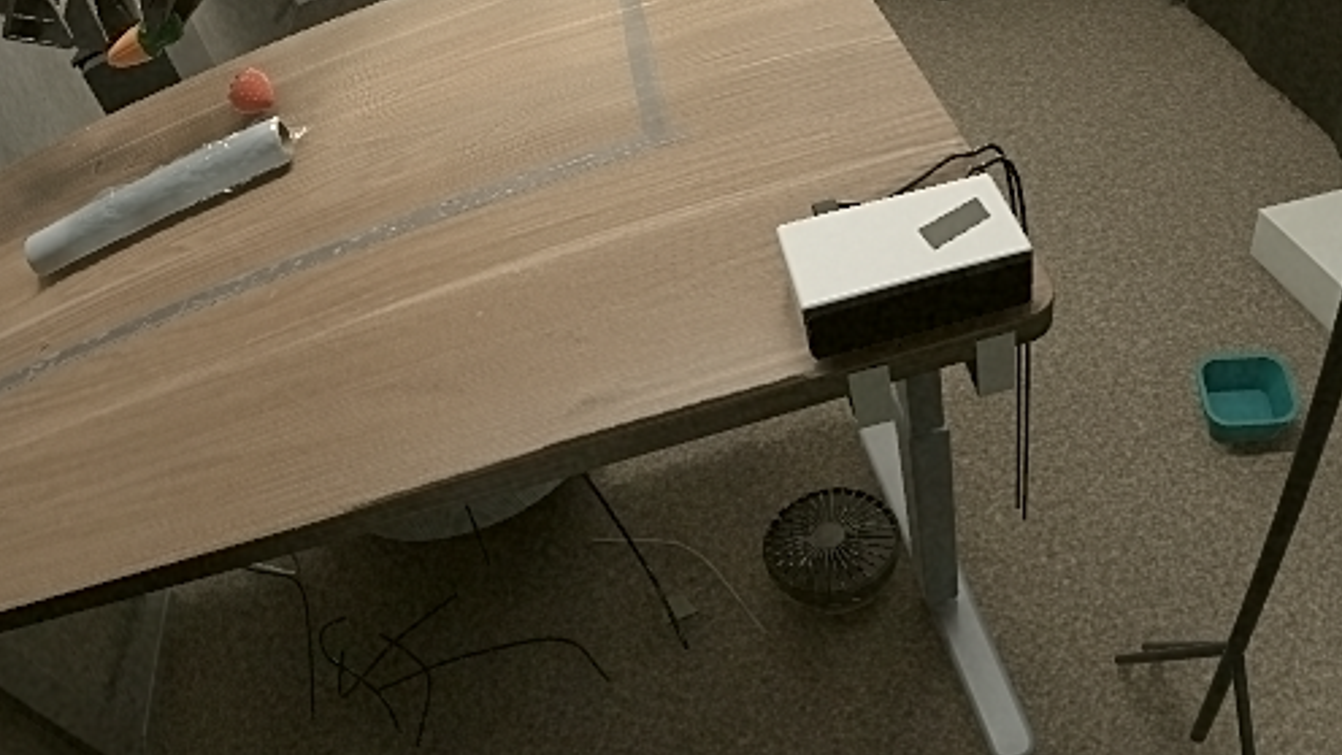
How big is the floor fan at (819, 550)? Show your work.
Actual size ≈ 21.1 cm
Edge pixels: (763, 550), (900, 550)
Apparent size = 900 - 763 = 137 px
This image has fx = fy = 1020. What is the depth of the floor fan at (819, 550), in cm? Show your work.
Depth = focal length * actual size / apparent size = 1020 * 21.1 / 137 = 157.1 cm
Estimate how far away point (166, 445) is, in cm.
62.7
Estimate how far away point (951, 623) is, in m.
1.42
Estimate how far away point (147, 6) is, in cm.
78.8
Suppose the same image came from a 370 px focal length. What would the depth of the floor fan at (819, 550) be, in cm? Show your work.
Depth = focal length * actual size / apparent size = 370 * 21.1 / 137 = 57.0 cm
